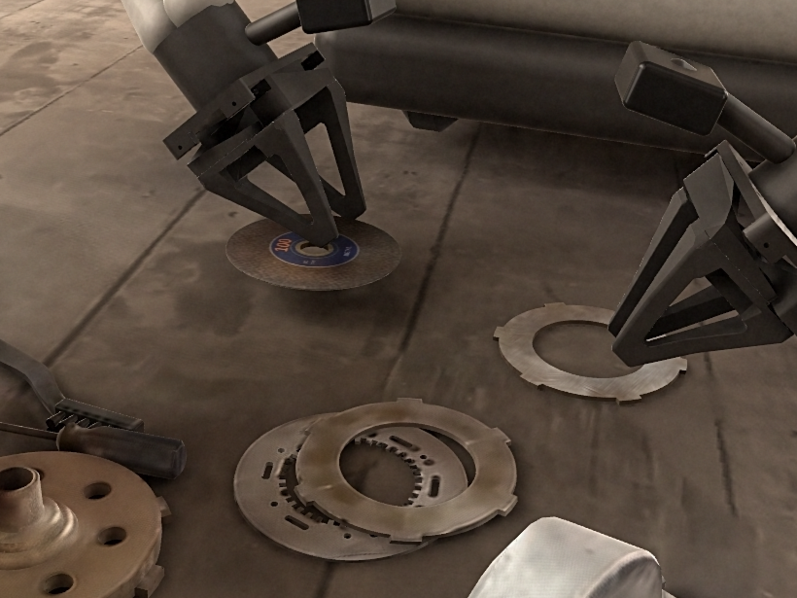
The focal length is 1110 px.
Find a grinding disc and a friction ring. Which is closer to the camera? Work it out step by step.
Grinding disc: at (280, 258), depth ≈ 61.6 cm
Friction ring: at (491, 491), depth ≈ 46.8 cm
Depths: 46.8 < 61.6
Answer: friction ring
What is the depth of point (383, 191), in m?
0.783
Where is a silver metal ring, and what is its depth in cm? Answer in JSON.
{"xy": [564, 384], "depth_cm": 55.4}
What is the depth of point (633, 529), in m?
0.459
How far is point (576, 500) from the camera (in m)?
0.474
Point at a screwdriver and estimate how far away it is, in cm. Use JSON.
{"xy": [157, 457], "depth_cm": 46.3}
